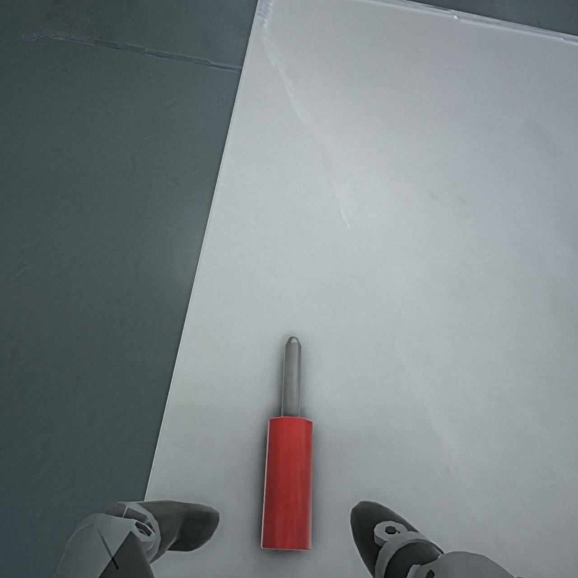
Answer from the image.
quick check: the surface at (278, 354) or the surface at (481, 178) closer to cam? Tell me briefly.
The surface at (278, 354).
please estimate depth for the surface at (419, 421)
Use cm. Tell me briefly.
18.5 centimeters or so.
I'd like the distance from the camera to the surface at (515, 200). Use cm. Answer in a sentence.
The depth is 25.4 centimeters.
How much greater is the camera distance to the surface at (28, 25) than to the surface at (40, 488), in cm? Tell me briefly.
Looks like 53.5 centimeters.
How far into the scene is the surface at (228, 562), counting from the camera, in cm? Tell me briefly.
About 15.3 centimeters.
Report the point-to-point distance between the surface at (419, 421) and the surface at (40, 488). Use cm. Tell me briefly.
approx 77.9 centimeters
